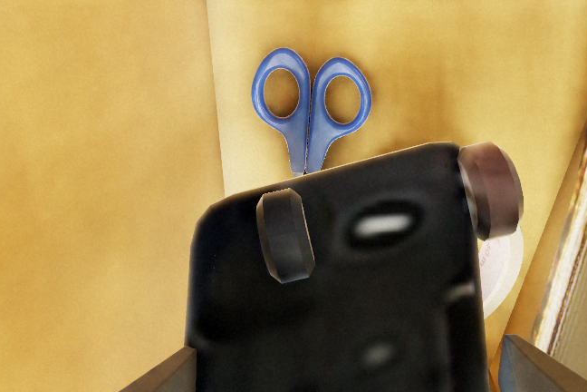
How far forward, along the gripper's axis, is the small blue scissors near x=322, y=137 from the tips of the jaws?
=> 4.7 in forward.
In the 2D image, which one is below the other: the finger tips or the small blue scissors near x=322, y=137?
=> The finger tips appear below the small blue scissors near x=322, y=137 in the 2D image.
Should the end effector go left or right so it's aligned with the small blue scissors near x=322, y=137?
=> Looks like left.
